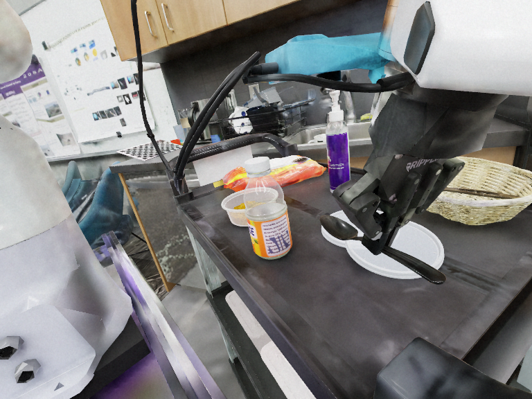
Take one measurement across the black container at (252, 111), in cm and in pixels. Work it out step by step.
Real span ~ 17.0 cm
Edges: (246, 113), (281, 105)
Apparent span = sqrt((281 - 246)**2 + (113 - 105)**2) = 36 px
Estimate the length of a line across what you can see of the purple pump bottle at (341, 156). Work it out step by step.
Real span ~ 4.5 cm
Edges: (327, 157), (349, 156)
Apparent span = sqrt((349 - 327)**2 + (157 - 156)**2) = 22 px
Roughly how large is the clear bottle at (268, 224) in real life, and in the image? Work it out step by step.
Real span ~ 12.9 cm
Edges: (259, 172), (274, 258)
Apparent span = sqrt((274 - 259)**2 + (258 - 172)**2) = 87 px
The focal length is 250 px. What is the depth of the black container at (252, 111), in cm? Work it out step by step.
Distance from the camera = focal length * real span / apparent span = 250 * 17.0 / 36 = 118.1 cm
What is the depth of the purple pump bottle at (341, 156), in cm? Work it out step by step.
Distance from the camera = focal length * real span / apparent span = 250 * 4.5 / 22 = 51.1 cm
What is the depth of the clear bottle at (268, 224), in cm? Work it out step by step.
Distance from the camera = focal length * real span / apparent span = 250 * 12.9 / 87 = 37.1 cm
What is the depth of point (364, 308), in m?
0.263
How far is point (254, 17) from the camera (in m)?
1.061
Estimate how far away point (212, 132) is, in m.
1.350
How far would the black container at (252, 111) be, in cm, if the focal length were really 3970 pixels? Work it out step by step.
Distance from the camera = focal length * real span / apparent span = 3970 * 17.0 / 36 = 1874.7 cm
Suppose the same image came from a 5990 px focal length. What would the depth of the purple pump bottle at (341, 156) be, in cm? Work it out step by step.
Distance from the camera = focal length * real span / apparent span = 5990 * 4.5 / 22 = 1225.2 cm
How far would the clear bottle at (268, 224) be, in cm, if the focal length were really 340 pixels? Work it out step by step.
Distance from the camera = focal length * real span / apparent span = 340 * 12.9 / 87 = 50.4 cm
